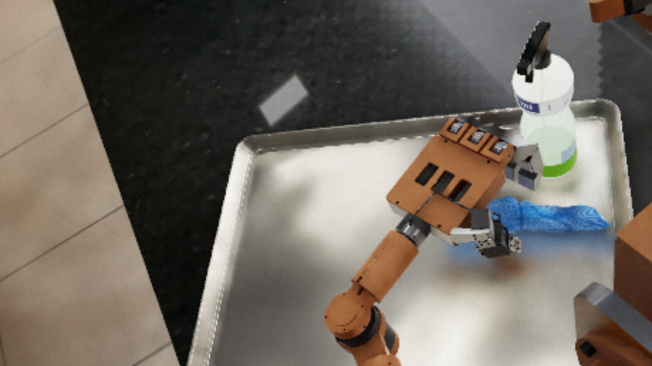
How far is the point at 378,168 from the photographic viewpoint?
127.6 cm

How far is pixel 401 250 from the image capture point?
0.970 metres

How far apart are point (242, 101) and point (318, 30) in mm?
225

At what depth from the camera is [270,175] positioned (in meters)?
1.344

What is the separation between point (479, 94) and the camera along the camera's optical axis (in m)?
1.302

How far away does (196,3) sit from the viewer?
5.631 ft

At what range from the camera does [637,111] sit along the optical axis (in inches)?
46.58

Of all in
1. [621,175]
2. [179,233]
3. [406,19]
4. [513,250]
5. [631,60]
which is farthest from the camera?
[406,19]

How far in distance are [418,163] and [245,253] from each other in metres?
0.384

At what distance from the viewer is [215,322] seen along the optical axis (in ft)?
3.933

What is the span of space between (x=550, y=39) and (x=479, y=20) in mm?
146

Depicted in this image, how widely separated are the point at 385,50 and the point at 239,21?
0.379 metres

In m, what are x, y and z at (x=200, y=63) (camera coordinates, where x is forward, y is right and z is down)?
(1.589, -0.274, -0.263)

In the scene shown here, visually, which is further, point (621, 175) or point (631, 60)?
point (631, 60)

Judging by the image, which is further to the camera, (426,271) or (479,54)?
(479,54)

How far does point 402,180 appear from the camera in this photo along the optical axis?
1029 mm

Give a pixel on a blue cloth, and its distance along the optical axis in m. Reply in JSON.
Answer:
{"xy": [507, 210], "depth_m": 1.082}

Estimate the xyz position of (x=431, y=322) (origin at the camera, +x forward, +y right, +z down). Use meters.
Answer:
(1.085, 0.157, 0.209)
